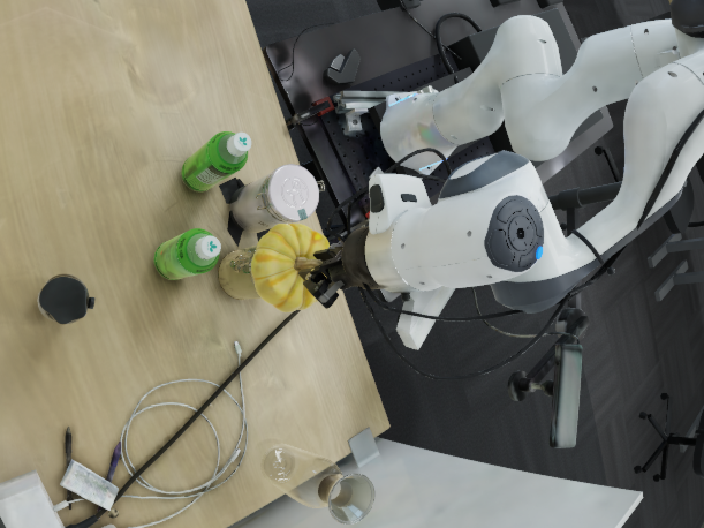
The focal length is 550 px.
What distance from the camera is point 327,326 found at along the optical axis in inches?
41.88

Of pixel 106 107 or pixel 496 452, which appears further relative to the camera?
pixel 496 452

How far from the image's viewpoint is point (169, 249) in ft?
2.60

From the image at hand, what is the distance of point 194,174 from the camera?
869 millimetres

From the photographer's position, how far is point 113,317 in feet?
2.74

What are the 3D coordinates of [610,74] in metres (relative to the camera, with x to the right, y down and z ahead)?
(0.383, -0.278, 0.717)

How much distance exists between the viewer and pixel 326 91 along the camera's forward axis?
109.9cm

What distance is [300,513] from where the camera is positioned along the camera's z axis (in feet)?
3.13

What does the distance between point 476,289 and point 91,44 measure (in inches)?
75.15

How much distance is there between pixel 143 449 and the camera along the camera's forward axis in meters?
0.84

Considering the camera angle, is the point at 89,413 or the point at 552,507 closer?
the point at 552,507

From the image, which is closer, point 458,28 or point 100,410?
point 100,410

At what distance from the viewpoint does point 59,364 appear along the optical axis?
2.553ft

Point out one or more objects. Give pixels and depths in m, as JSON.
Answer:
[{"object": "white box", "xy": [13, 507], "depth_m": 0.659}, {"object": "clear container", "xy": [294, 476], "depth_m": 0.837}, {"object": "pale pink canister", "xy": [262, 210], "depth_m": 0.869}, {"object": "green bottle", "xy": [211, 156], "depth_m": 0.795}]

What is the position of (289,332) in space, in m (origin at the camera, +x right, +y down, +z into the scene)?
(-0.116, 0.128, 1.016)

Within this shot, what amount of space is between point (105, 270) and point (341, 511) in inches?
21.03

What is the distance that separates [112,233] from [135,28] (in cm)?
38.0

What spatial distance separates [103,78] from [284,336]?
1.868 feet
